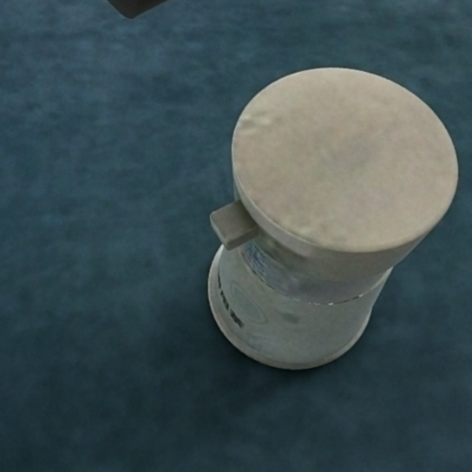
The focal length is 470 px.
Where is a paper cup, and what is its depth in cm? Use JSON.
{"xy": [287, 344], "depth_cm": 17.3}
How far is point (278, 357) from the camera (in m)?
0.19
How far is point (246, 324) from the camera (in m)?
0.17
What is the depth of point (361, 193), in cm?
10.6
